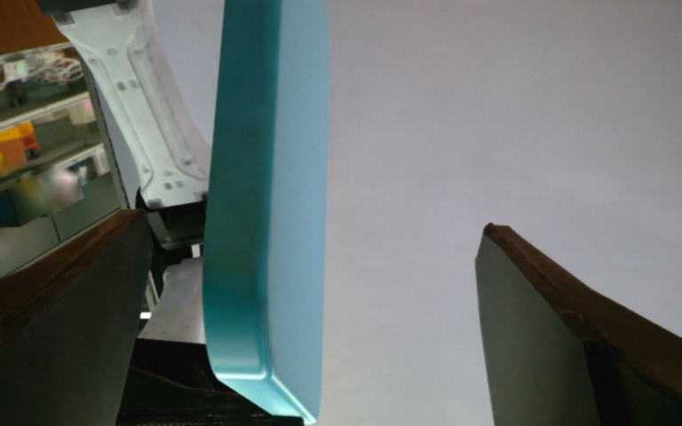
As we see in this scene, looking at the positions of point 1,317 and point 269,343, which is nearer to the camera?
point 1,317

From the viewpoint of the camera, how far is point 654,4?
683 mm

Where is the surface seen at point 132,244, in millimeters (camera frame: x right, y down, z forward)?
(-40, 6, 137)

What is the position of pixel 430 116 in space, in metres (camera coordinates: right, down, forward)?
(0.098, -0.106, 0.795)

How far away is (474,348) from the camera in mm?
883

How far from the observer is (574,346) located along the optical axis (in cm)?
9.6

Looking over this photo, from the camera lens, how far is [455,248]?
0.843 metres

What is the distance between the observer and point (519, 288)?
12.1 centimetres

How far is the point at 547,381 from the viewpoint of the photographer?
4.19 inches

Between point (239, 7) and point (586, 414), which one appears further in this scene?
point (239, 7)

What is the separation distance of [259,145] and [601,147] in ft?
2.184

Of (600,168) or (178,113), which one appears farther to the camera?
(600,168)

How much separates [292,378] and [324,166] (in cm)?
14.7

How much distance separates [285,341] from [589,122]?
2.103ft

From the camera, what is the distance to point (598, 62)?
2.356ft

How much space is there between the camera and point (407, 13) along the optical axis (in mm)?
763

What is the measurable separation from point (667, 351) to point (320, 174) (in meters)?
0.212
